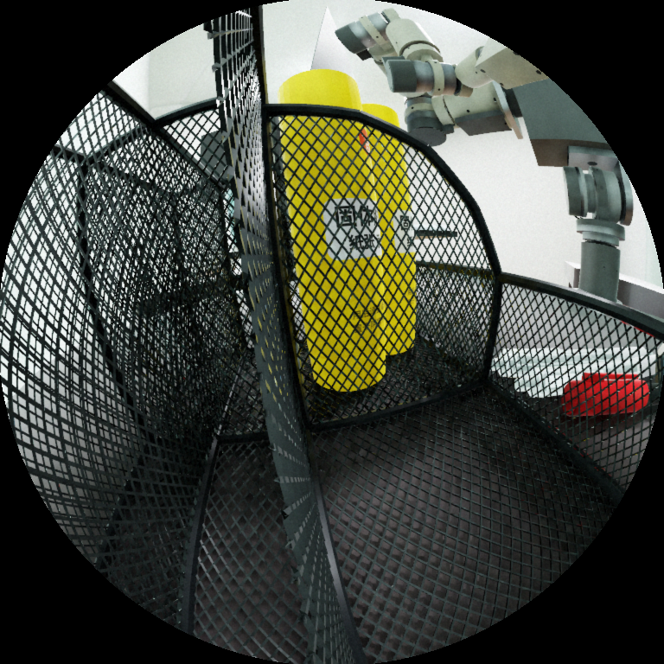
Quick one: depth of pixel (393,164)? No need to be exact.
3 inches
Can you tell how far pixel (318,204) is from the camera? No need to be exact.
2 inches
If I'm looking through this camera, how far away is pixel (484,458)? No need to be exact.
2 inches
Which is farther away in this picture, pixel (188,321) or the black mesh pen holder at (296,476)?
pixel (188,321)
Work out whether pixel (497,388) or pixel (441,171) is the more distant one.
pixel (497,388)
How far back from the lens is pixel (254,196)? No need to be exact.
1 inch
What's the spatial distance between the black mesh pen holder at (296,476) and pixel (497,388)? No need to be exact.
3 inches
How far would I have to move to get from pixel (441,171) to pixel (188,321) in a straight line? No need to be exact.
3 inches
